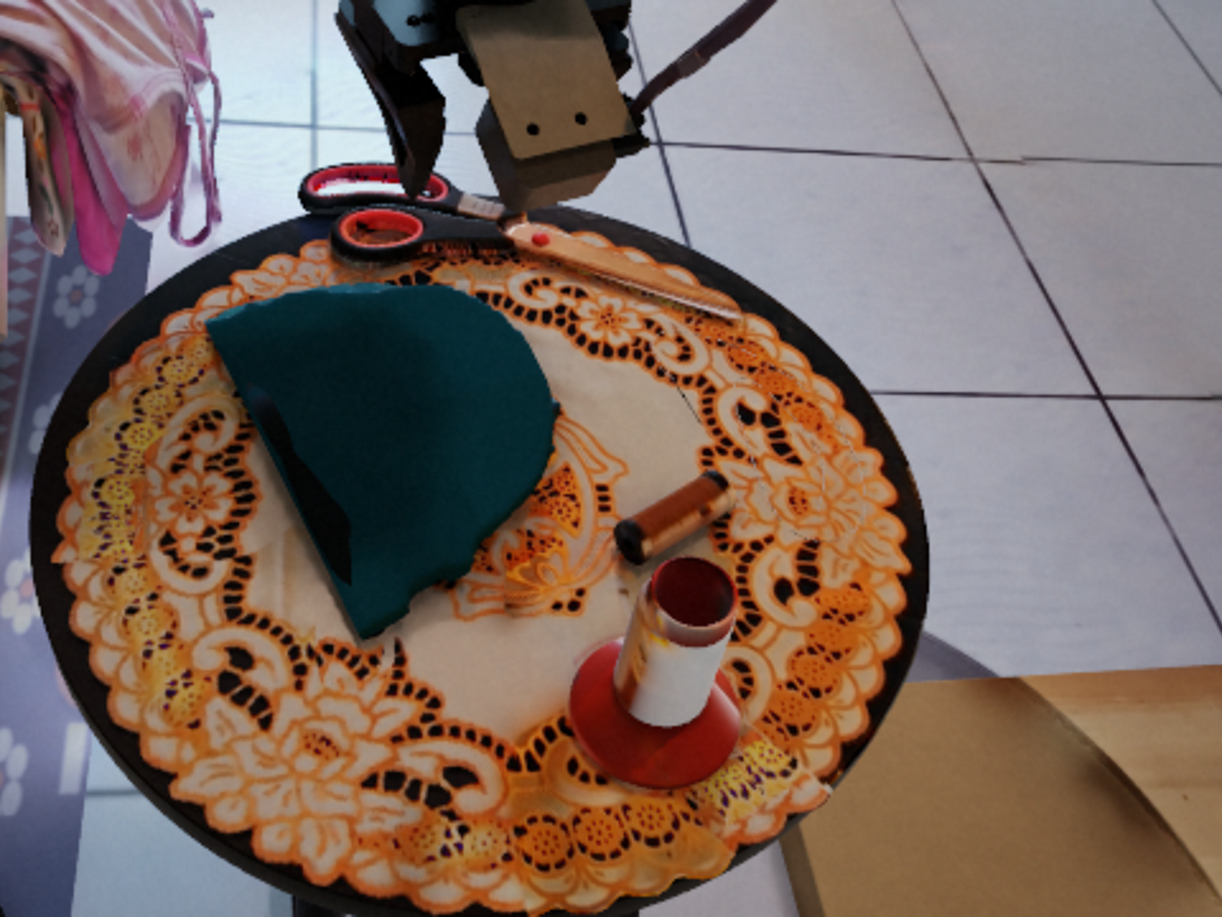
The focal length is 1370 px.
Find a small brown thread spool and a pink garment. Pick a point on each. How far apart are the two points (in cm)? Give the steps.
Small brown thread spool: at (660, 523), depth ≈ 62.9 cm
Pink garment: at (126, 103), depth ≈ 85.7 cm
Difference in the image plane ≈ 40.0 cm
Depth difference = 85.7 - 62.9 = 22.8 cm
Distance = √(difference in the image plane² + depth difference²) = √(40.0² + 22.8²) = 46.0 cm
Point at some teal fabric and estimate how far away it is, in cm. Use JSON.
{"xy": [372, 482], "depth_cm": 64.2}
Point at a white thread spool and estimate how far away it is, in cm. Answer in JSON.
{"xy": [632, 709], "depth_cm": 56.2}
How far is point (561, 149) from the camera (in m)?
0.507
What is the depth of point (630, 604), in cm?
62.5
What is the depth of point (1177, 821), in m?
1.255
